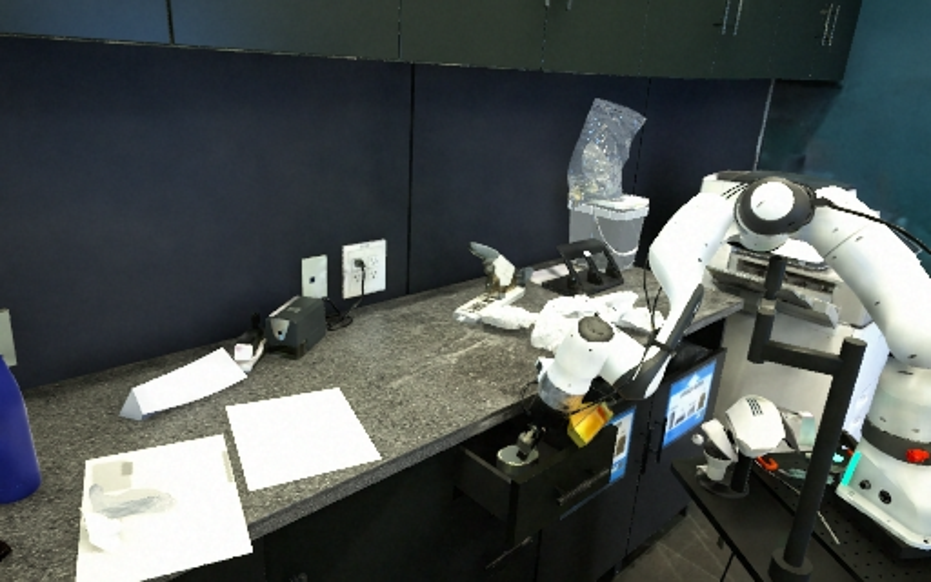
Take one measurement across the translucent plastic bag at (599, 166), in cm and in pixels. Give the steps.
True size ≈ 34.1 cm
Edge pixels: (588, 201), (619, 105)
Size in pixels = √((619 − 588)² + (201 − 105)²) = 101 px
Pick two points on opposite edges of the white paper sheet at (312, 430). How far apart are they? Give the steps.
True size ≈ 21.8 cm
Edge pixels: (238, 449), (357, 419)
Size in pixels = √((357 − 238)² + (449 − 419)²) = 123 px
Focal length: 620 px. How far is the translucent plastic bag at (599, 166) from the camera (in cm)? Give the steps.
Distance = focal length × true size / size in pixels = 620 × 34.1 / 101 = 209.3 cm
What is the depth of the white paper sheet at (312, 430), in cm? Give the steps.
Distance = focal length × true size / size in pixels = 620 × 21.8 / 123 = 109.9 cm
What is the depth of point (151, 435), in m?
1.099
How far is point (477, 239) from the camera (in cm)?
198.2
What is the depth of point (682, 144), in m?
2.700
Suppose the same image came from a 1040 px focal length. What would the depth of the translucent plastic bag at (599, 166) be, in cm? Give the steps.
Distance = focal length × true size / size in pixels = 1040 × 34.1 / 101 = 351.1 cm
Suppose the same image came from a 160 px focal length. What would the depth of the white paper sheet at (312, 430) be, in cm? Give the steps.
Distance = focal length × true size / size in pixels = 160 × 21.8 / 123 = 28.4 cm
